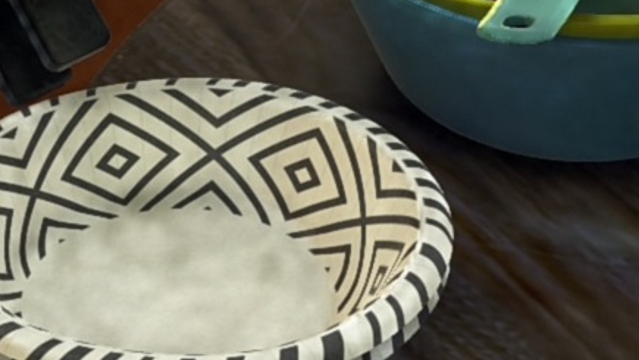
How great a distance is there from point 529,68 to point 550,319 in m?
0.075

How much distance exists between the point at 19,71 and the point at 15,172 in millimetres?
35

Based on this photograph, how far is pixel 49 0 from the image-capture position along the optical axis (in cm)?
74.2

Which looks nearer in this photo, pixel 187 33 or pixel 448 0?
pixel 448 0

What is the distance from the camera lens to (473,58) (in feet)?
2.526

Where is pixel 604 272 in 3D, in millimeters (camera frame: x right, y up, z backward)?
(85, -28, -770)

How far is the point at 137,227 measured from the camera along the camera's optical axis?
0.769m

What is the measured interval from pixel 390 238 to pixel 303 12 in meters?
0.174

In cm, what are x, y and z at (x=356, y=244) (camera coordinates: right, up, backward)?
(1.1, -1.9, -74.8)

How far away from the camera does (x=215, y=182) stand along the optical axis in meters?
0.778

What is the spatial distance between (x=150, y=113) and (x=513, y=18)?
0.120 meters

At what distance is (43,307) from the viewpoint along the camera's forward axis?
73.7 centimetres

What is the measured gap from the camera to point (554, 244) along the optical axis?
0.781m

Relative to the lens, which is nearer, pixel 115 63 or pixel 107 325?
pixel 107 325

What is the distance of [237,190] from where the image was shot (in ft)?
2.547

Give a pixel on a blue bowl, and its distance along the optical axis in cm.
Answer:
[600, 85], 76.7 cm

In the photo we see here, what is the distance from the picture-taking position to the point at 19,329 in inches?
26.38

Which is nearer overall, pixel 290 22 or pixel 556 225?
pixel 556 225

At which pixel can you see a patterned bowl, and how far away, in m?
(128, 228), 0.768 m
